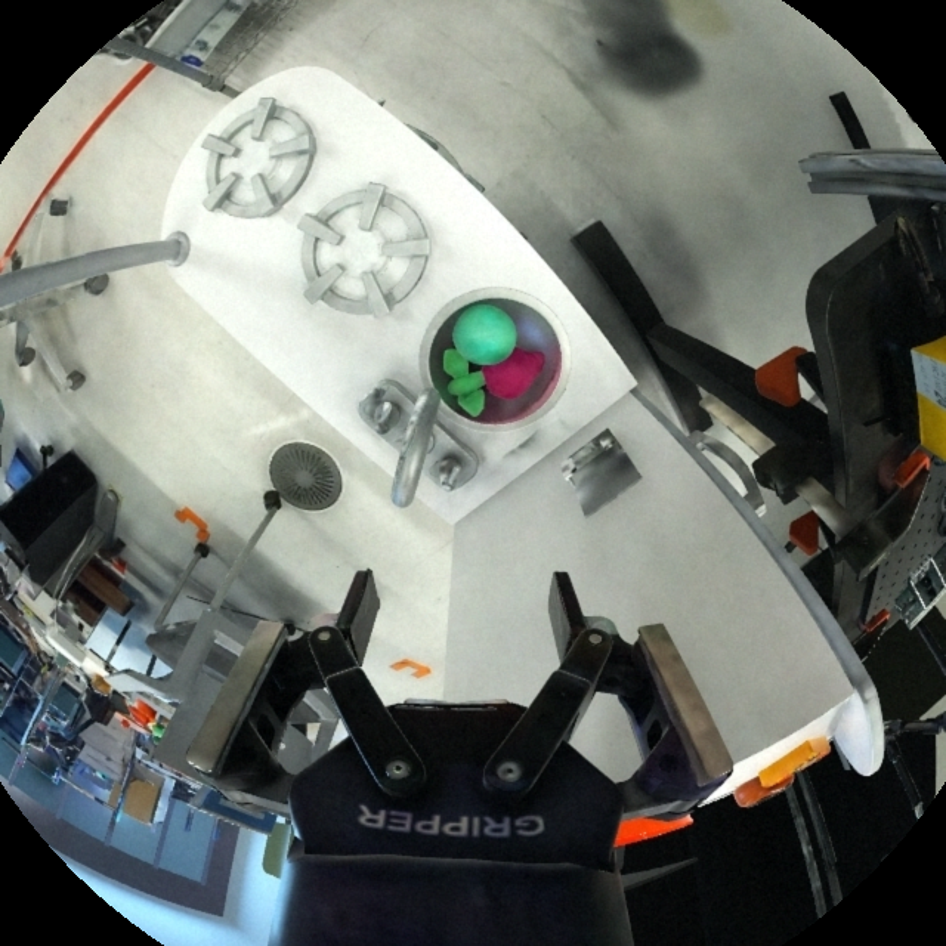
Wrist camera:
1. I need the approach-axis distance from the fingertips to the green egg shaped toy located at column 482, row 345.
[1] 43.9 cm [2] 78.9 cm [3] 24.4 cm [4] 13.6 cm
3
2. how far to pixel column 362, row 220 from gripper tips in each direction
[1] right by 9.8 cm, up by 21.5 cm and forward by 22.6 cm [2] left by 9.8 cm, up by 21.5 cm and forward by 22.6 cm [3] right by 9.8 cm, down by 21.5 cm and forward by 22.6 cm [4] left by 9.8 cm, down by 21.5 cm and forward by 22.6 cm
2
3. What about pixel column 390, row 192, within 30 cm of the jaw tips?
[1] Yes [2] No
2
